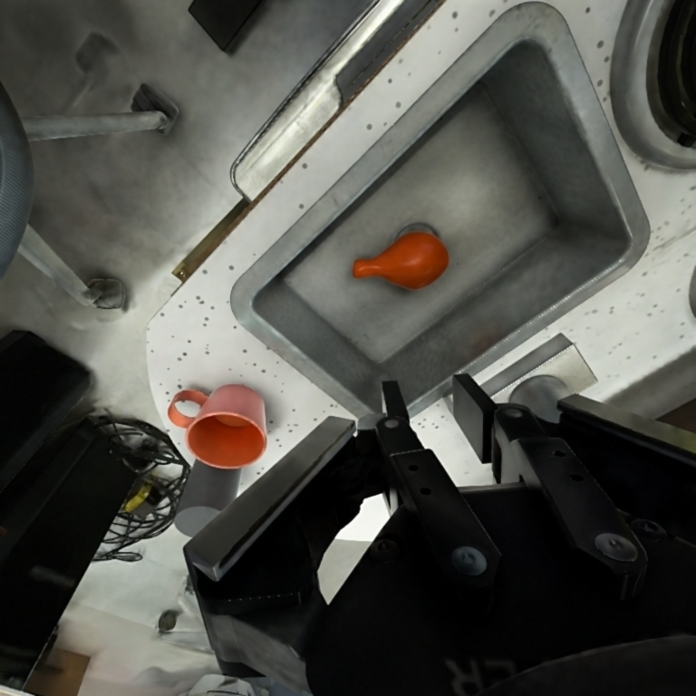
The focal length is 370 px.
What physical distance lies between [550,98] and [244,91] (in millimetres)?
610

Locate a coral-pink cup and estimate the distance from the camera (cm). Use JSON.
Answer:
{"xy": [223, 439], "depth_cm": 30.0}

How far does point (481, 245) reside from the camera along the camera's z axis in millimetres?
316

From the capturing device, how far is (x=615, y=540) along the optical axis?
0.064 meters

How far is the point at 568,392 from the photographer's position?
0.894 feet

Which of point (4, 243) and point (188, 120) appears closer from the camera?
point (4, 243)

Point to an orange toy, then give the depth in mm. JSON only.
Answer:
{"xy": [416, 269], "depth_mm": 292}

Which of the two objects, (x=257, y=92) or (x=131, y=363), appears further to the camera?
(x=131, y=363)

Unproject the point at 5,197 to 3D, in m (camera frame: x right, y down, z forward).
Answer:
(-0.291, -0.128, 0.314)

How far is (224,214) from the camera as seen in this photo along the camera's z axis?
2.472 ft

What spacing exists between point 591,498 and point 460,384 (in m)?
0.077

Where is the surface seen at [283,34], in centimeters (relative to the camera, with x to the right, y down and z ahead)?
(-10.7, -51.9, 61.1)

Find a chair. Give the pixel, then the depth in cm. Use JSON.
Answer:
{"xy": [18, 128], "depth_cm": 30.8}

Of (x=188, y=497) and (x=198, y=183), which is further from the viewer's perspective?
(x=198, y=183)

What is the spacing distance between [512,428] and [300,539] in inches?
2.71

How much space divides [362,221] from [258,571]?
269 mm

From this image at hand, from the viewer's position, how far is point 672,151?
0.215 metres

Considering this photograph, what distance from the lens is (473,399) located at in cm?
13.6

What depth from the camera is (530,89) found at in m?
0.222

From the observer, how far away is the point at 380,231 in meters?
0.303
